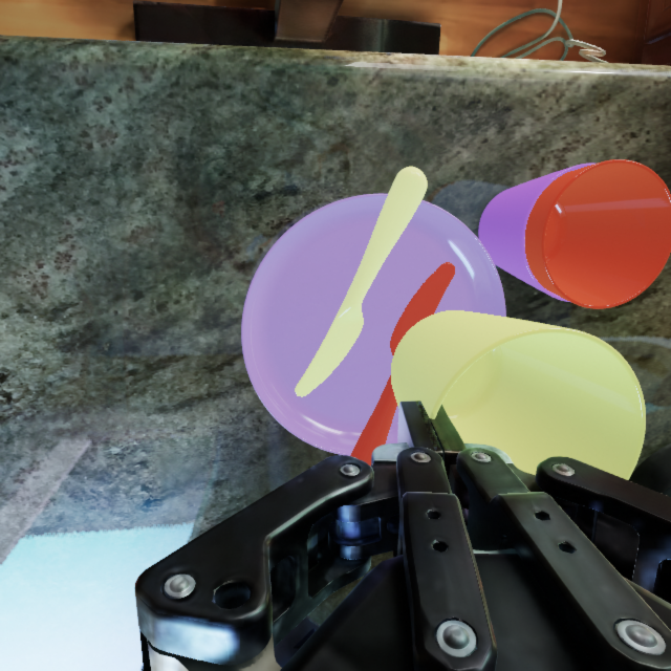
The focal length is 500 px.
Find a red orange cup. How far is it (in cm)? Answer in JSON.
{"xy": [577, 253], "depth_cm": 32.6}
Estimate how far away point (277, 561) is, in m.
0.097
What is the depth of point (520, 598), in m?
0.084
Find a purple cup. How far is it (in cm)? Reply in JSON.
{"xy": [504, 249], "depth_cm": 30.1}
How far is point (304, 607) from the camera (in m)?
0.108
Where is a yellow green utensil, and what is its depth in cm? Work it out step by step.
Pixel: (383, 235)
Edges: (314, 388), (419, 169)
Span in pixels = √((419 - 314)² + (388 - 169)²) = 243 px
Real span ≈ 16.5 cm
Depth = focal length × real span / span in pixels = 500 × 16.5 / 243 = 34.0 cm
